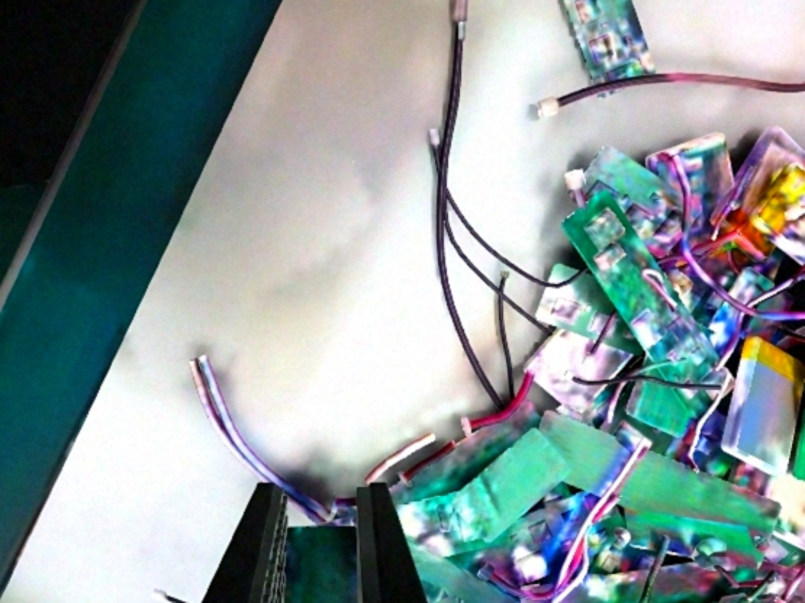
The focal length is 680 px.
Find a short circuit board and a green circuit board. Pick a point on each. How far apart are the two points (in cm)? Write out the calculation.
Short circuit board: at (605, 45), depth ~ 18.9 cm
Green circuit board: at (633, 263), depth ~ 18.4 cm
Difference in the image plane ~ 6.1 cm
Depth difference = 18.9 - 18.4 = 0.5 cm
Total distance = sqrt(difference in the image plane**2 + depth difference**2) = sqrt(6.1**2 + 0.5**2) = 6.1 cm
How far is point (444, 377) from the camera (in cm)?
20.4
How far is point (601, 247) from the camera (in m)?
0.18
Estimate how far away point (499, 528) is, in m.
0.19
